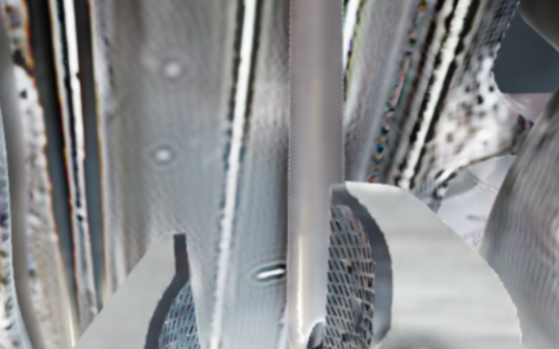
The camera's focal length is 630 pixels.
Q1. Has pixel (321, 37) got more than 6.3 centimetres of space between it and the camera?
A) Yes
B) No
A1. A) Yes

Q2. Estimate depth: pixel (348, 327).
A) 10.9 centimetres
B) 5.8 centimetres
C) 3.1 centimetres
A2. A) 10.9 centimetres

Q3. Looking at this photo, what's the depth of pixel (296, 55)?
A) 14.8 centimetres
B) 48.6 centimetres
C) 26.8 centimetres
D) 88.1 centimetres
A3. A) 14.8 centimetres

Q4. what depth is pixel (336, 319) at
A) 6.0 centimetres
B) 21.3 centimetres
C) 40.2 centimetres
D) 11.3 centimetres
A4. D) 11.3 centimetres

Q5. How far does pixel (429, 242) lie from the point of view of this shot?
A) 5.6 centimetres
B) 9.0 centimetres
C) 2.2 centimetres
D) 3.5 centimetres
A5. B) 9.0 centimetres

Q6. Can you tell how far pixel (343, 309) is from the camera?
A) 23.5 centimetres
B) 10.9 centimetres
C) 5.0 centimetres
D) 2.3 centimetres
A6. B) 10.9 centimetres

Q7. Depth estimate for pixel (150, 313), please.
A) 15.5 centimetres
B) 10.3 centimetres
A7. B) 10.3 centimetres

